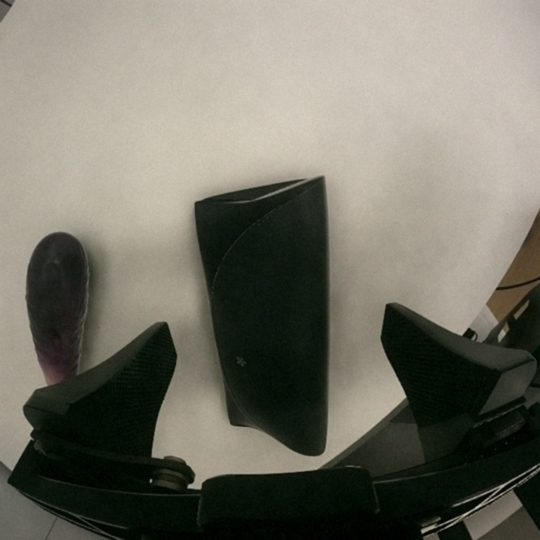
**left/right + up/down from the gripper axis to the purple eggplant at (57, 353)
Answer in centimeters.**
Left by 14.6 centimeters, down by 3.3 centimeters

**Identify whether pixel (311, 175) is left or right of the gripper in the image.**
Right

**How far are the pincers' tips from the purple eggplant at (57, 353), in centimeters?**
15.0 centimeters

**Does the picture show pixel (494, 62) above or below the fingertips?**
Above

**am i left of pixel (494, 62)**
Yep

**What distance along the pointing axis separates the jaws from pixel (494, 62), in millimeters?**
73 millimeters

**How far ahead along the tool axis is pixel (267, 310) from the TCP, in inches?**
0.3 inches

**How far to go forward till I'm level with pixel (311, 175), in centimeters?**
5.7 centimeters

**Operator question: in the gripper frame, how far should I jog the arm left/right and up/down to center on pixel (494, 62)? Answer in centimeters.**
Right by 18.3 centimeters, up by 18.3 centimeters

